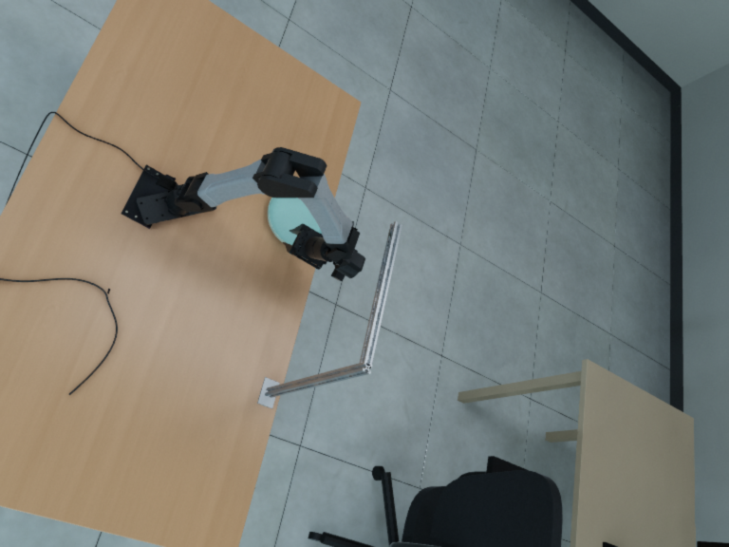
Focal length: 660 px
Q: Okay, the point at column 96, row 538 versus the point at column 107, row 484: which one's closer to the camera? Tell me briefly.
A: The nearer one is the point at column 107, row 484.
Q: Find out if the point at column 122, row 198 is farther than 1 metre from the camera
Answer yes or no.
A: yes
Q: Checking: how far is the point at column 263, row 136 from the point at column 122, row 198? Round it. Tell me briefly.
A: It's about 0.5 metres.
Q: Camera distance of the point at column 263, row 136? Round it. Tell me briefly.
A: It's 1.9 metres away.
